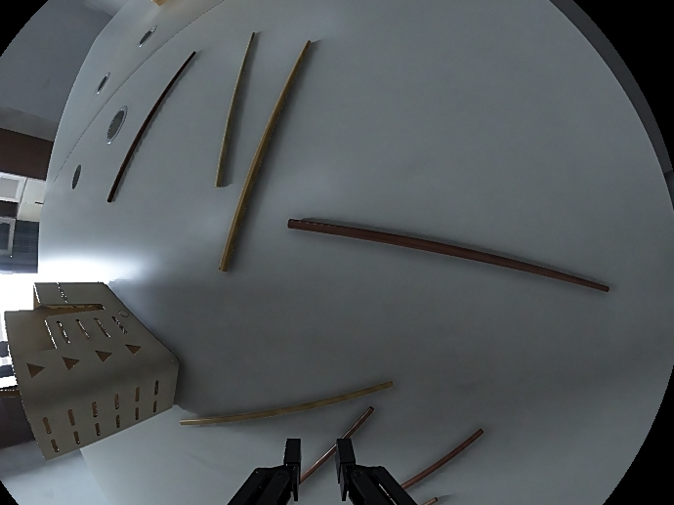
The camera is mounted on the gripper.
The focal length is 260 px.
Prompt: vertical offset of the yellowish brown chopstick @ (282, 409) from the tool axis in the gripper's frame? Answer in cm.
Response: 1.2 cm down

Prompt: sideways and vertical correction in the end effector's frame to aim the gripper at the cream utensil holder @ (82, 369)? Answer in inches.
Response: 7.4 in left; 0.8 in up

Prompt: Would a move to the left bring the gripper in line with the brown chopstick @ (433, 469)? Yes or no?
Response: no

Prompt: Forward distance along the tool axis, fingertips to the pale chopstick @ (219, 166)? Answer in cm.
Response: approx. 9.7 cm

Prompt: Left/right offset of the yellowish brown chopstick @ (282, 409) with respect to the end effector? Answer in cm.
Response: 2.6 cm left

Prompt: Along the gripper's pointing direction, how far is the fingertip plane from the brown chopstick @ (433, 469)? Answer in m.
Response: approx. 0.014 m

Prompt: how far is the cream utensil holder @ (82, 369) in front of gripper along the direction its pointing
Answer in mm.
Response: approx. 19 mm

